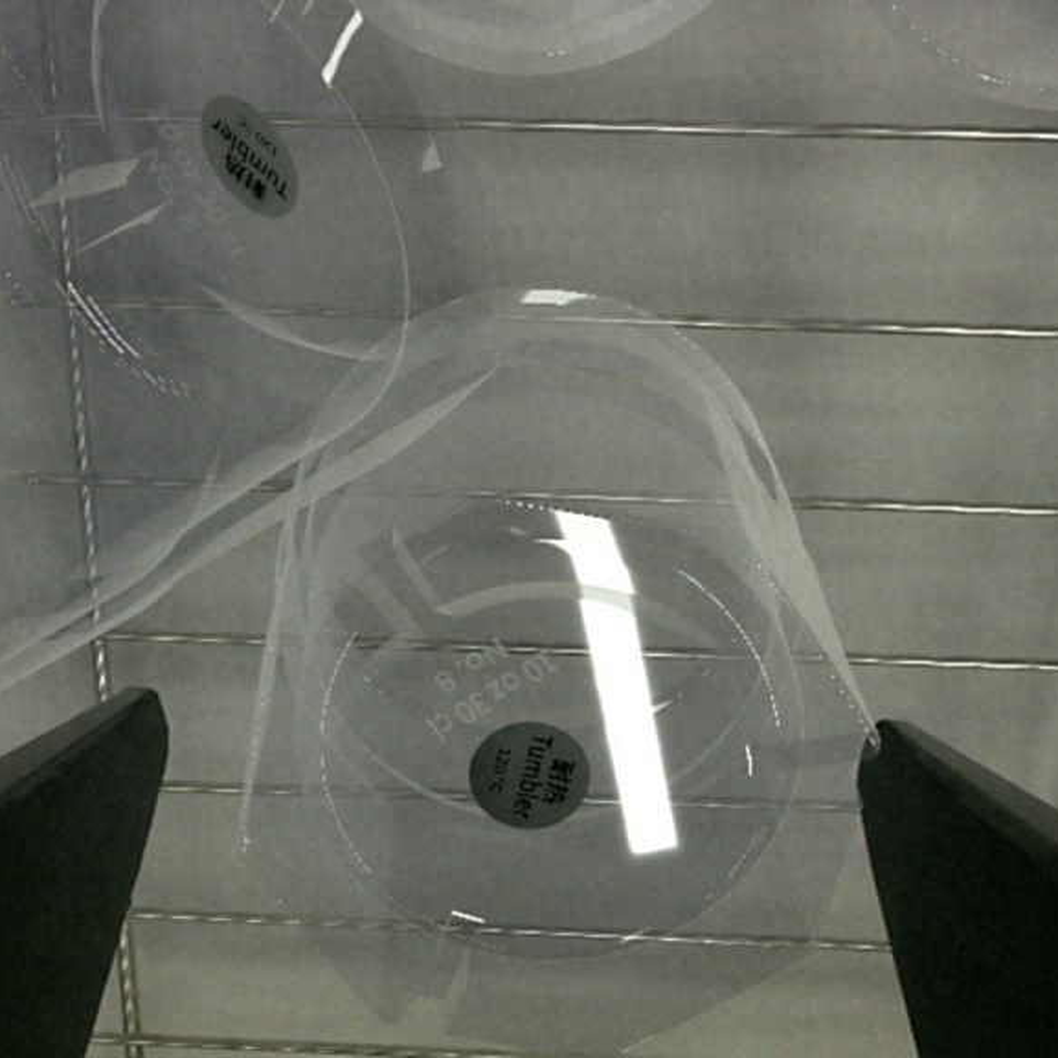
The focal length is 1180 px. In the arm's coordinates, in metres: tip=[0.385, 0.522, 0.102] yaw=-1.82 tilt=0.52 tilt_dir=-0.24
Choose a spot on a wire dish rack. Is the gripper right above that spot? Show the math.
Wire dish rack: pixel (590, 125)
Going straight down, the gripper lands at: (519, 479)
Error right in the image: about 0.008 m
Error up in the image: about 0.066 m
Image right, in the arm's axes = (cos(yaw), sin(yaw)) = (cos(-1.82), sin(-1.82)) = (-0.247, -0.969)
Image up, in the arm's axes = (-sin(yaw), cos(yaw)) = (0.969, -0.247)
Move = error right * image right + error up * image up = 0.008 * (-0.247, -0.969) + 0.066 * (0.969, -0.247) = (0.062, -0.024) m
Goal = tip + move = (0.385, 0.522) + (0.062, -0.024) = (0.447, 0.498) m
Distance to move = sqrt(0.062^2 + (-0.024)^2) = 0.066 m
Lined up (within 0.02 m)? 0.066 >= 0.02, so no
